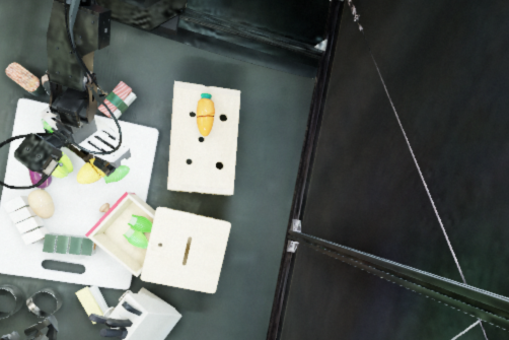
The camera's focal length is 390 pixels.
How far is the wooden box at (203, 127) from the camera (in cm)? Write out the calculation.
Real size ≈ 20.6 cm
Endpoints: (199, 192), (207, 87)
Apparent size = √((207 - 199)² + (192 - 87)²) = 105 px
Depth = focal length × real size / apparent size = 390 × 20.6 / 105 = 76.5 cm
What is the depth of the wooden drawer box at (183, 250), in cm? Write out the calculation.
Real size ≈ 15.0 cm
Endpoints: (148, 242), (222, 259)
Apparent size = √((222 - 148)² + (259 - 242)²) = 76 px
Depth = focal length × real size / apparent size = 390 × 15.0 / 76 = 77.0 cm
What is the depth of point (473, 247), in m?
0.35
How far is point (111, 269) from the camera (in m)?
0.85
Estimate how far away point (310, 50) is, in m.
0.92
